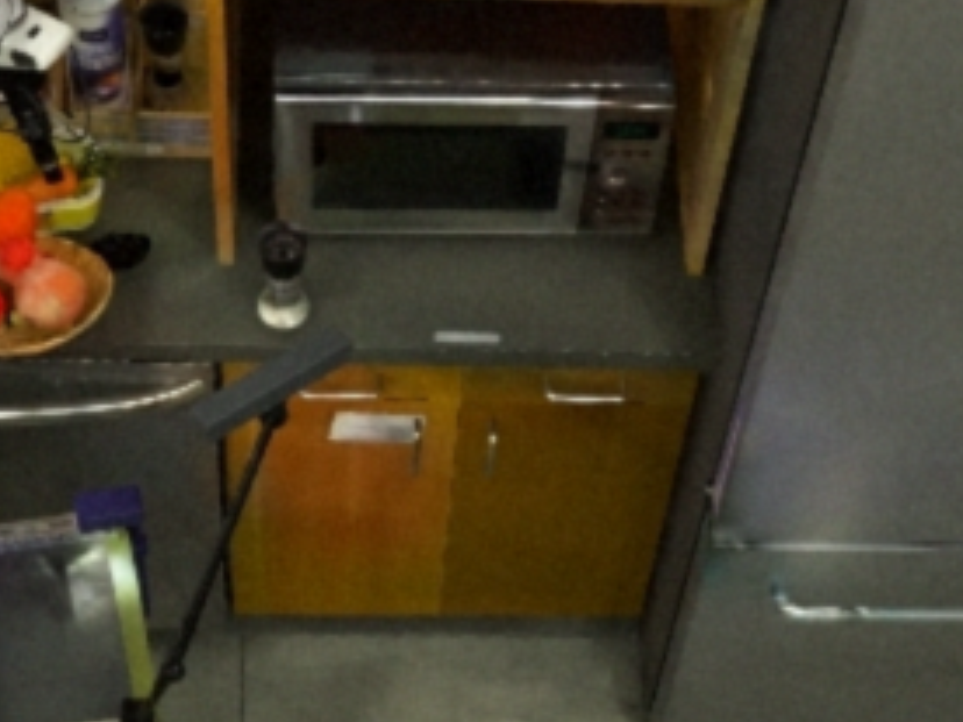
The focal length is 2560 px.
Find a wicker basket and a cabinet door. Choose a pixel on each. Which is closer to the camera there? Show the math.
Wicker basket: pixel (22, 340), depth ≈ 303.9 cm
Cabinet door: pixel (598, 507), depth ≈ 354.5 cm
Comparison: 303.9 < 354.5
Closer to the camera: wicker basket
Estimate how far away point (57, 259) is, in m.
3.023
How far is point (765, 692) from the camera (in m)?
3.643
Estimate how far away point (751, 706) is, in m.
3.681
